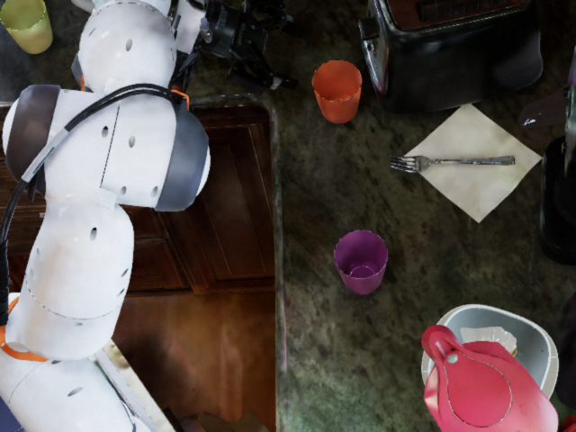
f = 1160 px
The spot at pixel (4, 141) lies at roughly 4 ft from the camera.
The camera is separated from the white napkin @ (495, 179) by 6 ft.
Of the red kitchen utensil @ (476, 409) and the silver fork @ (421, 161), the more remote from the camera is the silver fork.
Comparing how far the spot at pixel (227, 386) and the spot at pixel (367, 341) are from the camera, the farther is the spot at pixel (227, 386).
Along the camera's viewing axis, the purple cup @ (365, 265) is 6 ft out.
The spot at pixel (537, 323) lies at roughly 5 ft from the camera.
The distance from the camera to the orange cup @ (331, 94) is 6 ft.
